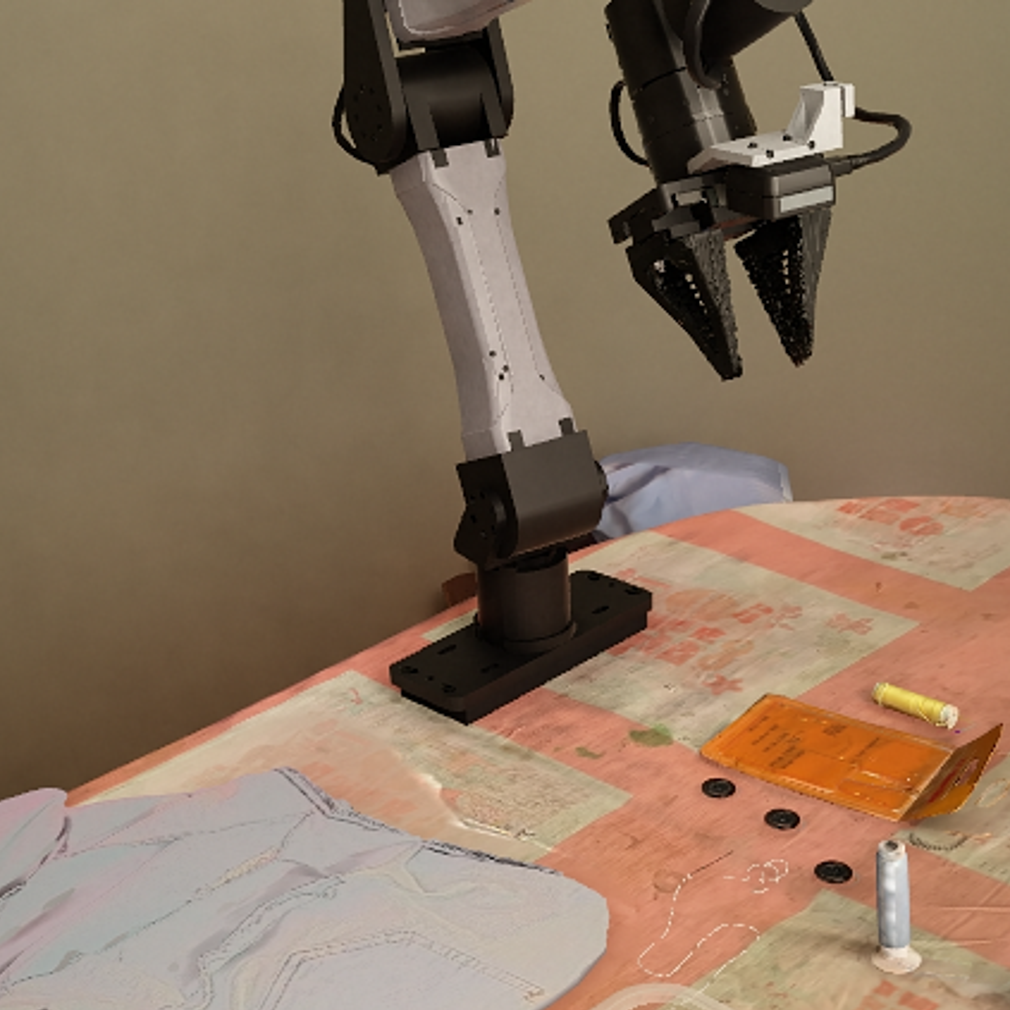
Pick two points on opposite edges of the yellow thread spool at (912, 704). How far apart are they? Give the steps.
Actual size ≈ 5.5 cm
Endpoints: (873, 691), (957, 719)
Size in the image = √((957 − 873)² + (719 − 691)²) = 89 px
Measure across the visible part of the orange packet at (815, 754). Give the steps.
Actual size ≈ 16.8 cm
Endpoints: (709, 740), (981, 777)
Size in the image = √((981 − 709)² + (777 − 740)²) = 275 px
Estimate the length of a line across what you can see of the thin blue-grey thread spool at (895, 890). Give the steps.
Actual size ≈ 7.2 cm
Endpoints: (895, 840), (895, 973)
Size in the image = 973 − 840 = 133 px
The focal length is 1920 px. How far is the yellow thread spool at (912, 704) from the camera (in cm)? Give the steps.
Depth = focal length × actual size / size in the image = 1920 × 5.5 / 89 = 118.7 cm
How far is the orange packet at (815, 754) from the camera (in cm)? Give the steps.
Depth = focal length × actual size / size in the image = 1920 × 16.8 / 275 = 117.3 cm
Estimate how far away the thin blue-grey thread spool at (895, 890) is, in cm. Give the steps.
Depth = focal length × actual size / size in the image = 1920 × 7.2 / 133 = 103.9 cm
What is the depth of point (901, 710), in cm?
121.8
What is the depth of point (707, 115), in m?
0.976
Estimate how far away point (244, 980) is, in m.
1.000
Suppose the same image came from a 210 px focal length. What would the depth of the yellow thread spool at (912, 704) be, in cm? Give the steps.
Depth = focal length × actual size / size in the image = 210 × 5.5 / 89 = 13.0 cm
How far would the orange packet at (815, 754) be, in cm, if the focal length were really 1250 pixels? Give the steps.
Depth = focal length × actual size / size in the image = 1250 × 16.8 / 275 = 76.4 cm
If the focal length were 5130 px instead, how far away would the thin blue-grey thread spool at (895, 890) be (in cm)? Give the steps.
Depth = focal length × actual size / size in the image = 5130 × 7.2 / 133 = 277.7 cm
